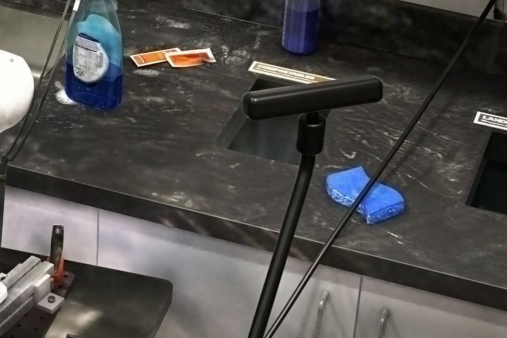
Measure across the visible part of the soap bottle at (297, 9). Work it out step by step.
Physical size: about 6.0 cm
Edge pixels: (284, 9), (318, 11)
Apparent size = sqrt((318 - 284)^2 + (11 - 9)^2) = 34 px
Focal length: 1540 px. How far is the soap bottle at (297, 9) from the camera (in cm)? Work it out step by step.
Depth = focal length * physical size / apparent size = 1540 * 6.0 / 34 = 271.8 cm
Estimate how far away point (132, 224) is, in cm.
235.3
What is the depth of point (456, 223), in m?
2.325
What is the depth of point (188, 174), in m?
2.379
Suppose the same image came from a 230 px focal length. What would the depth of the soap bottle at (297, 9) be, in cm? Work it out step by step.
Depth = focal length * physical size / apparent size = 230 * 6.0 / 34 = 40.6 cm
